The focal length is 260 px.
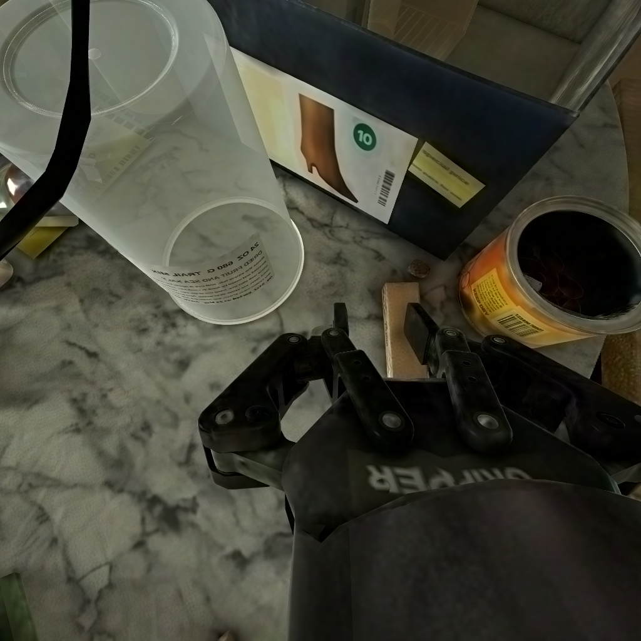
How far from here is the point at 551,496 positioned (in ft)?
0.111

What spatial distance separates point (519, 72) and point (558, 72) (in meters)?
0.039

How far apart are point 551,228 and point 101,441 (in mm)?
349

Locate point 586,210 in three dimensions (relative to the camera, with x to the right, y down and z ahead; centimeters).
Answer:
(15.9, -6.6, 15.6)

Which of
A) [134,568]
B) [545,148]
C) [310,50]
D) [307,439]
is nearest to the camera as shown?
[307,439]

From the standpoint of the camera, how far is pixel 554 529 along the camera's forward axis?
3.0cm

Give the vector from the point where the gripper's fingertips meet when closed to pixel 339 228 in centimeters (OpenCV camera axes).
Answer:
(-1.8, -7.6, 5.6)

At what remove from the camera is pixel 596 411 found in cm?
7.7

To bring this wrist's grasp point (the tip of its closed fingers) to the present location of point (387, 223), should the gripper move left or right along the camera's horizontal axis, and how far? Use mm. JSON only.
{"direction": "right", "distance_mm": 20}

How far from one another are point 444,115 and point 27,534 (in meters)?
0.348

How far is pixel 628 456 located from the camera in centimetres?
7.3

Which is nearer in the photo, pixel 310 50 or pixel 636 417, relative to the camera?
pixel 636 417

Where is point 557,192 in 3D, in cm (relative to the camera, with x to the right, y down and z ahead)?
(20.9, -11.3, 23.0)

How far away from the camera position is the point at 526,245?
19.7 cm

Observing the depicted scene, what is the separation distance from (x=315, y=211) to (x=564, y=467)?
0.220 metres

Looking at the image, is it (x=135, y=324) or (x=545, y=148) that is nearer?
(x=545, y=148)

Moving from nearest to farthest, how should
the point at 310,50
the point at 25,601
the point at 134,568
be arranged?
the point at 25,601, the point at 310,50, the point at 134,568

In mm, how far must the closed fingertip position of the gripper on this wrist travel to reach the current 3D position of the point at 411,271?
65

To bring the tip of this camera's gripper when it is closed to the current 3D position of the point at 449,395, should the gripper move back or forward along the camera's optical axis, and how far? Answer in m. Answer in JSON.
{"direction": "back", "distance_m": 0.080}

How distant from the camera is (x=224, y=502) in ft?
0.567

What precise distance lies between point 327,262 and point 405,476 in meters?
0.176

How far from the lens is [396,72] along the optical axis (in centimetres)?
12.2

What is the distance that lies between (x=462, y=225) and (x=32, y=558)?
351mm

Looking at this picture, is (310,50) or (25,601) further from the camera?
(310,50)

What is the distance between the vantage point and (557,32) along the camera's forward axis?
274mm

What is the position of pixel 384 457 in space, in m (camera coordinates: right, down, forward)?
(0.016, 0.035, 0.067)

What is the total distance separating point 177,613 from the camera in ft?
0.519
